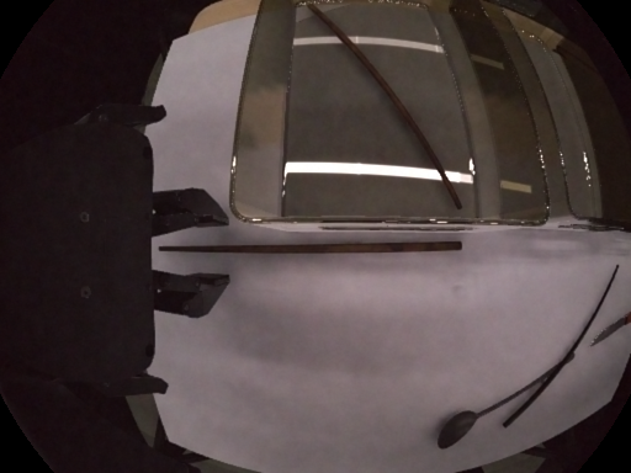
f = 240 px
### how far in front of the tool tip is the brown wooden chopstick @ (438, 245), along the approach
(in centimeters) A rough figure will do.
Approximately 1 cm.

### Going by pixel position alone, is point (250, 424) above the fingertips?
No.

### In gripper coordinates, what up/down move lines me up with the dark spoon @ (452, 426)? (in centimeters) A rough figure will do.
Down 16 cm.

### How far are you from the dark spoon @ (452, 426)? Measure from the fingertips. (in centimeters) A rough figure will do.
Approximately 26 cm.

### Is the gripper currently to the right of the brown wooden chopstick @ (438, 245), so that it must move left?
No.

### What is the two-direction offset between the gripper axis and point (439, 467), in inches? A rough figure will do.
Right 8 in and down 9 in.

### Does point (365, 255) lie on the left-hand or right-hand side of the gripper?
Right.

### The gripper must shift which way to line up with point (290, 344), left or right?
Right.

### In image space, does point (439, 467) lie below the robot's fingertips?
Yes.

